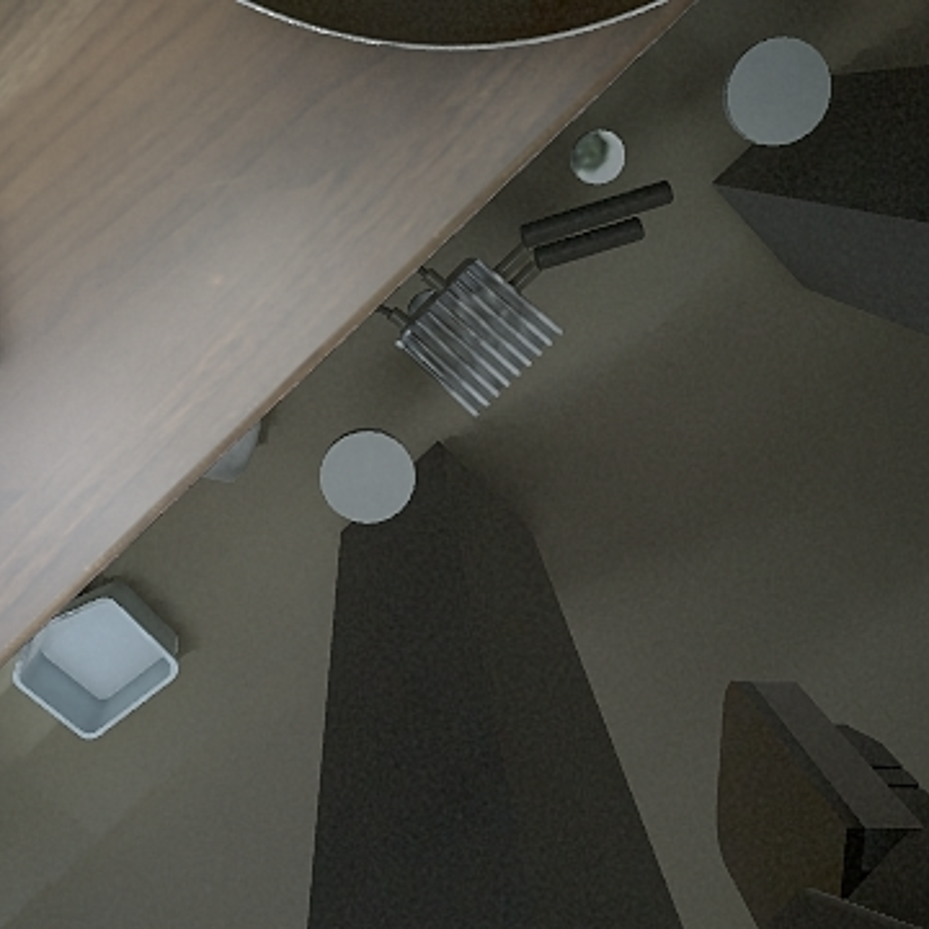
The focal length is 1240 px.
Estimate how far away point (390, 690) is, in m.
0.820
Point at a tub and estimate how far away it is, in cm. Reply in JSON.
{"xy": [101, 664], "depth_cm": 131.9}
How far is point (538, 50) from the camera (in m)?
0.331
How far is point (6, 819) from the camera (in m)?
1.374
